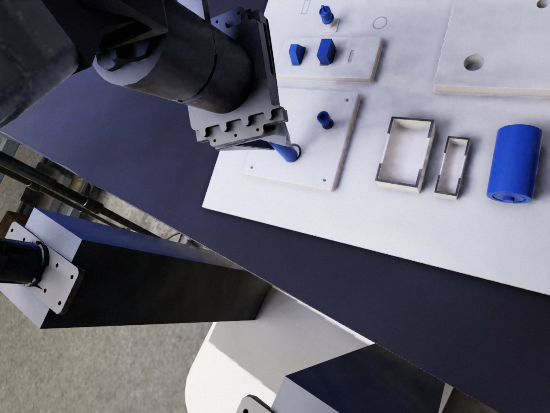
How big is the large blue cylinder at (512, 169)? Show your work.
Real span ~ 6.3 cm
Edges: (508, 202), (520, 124)
Span in the image = sqrt((520 - 508)**2 + (202 - 124)**2) = 79 px
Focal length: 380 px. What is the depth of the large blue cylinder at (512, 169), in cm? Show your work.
Depth = focal length * real span / span in the image = 380 * 6.3 / 79 = 30.3 cm
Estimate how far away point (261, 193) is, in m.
0.433
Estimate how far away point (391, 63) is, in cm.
40.3
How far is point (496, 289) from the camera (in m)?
0.319
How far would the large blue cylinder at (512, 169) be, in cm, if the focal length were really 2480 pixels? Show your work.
Depth = focal length * real span / span in the image = 2480 * 6.3 / 79 = 197.8 cm
